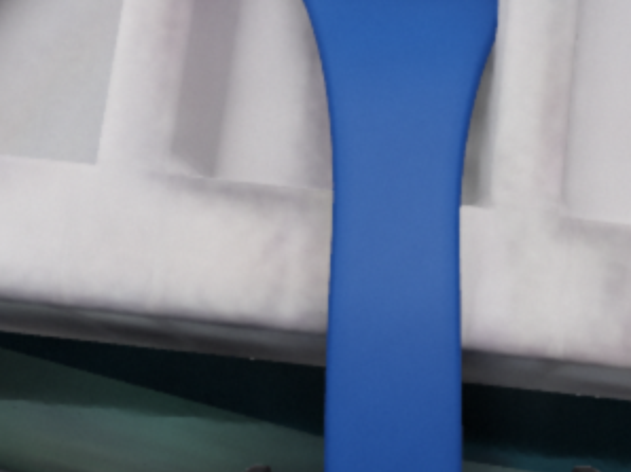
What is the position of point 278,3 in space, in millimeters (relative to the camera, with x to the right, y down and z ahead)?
(-6, -40, 144)

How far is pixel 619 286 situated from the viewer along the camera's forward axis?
0.109m

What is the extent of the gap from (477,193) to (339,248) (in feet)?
0.084

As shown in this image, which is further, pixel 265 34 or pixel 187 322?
pixel 265 34

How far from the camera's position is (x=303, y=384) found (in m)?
0.139

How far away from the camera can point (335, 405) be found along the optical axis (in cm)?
10.7

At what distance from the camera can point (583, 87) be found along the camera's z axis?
0.134 metres

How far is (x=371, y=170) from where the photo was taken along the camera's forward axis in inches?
4.58

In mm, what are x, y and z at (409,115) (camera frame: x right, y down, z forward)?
(14, -18, 119)

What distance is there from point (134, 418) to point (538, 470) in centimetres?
7.3

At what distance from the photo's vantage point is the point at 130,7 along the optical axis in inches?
5.03

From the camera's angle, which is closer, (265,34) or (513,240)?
(513,240)

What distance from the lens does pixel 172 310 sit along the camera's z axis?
116mm

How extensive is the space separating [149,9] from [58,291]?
0.044 meters

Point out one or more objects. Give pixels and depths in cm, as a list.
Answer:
- blue strap watch (394, 320): 10.8 cm

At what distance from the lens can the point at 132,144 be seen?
0.122m

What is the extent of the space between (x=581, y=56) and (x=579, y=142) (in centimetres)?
1.5
